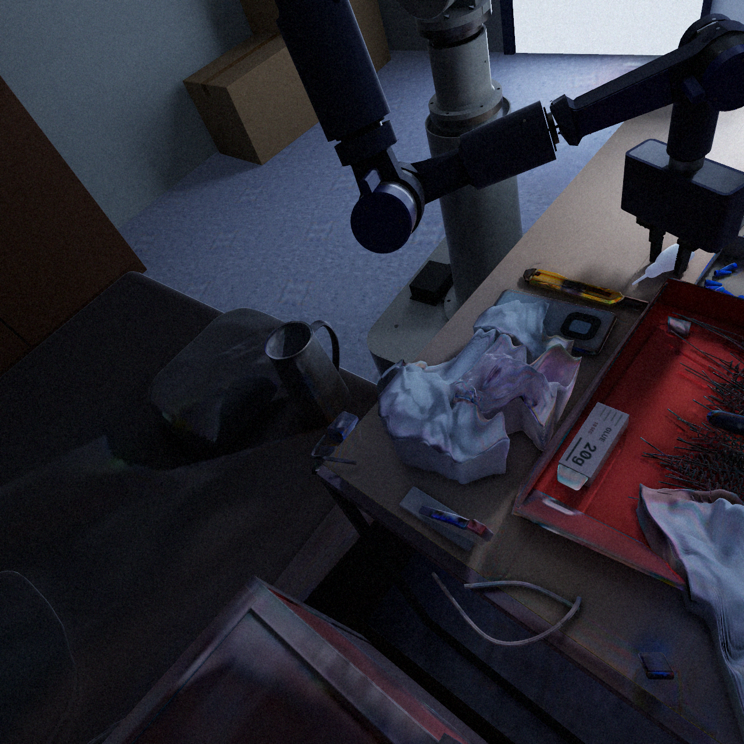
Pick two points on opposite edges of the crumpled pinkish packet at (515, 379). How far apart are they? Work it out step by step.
Physical span ≈ 12.1 cm
Endpoints: (476, 361), (566, 404)
Span in the image = √((566 − 476)² + (404 − 361)²) = 100 px
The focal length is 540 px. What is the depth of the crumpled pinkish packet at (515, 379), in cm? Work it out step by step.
Distance = focal length × physical span ÷ span in the image = 540 × 12.1 ÷ 100 = 65.3 cm
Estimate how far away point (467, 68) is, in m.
0.912
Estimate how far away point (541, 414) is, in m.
0.604
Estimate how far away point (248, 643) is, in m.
0.451
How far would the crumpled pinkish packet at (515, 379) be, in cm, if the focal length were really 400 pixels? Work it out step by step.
Distance = focal length × physical span ÷ span in the image = 400 × 12.1 ÷ 100 = 48.4 cm
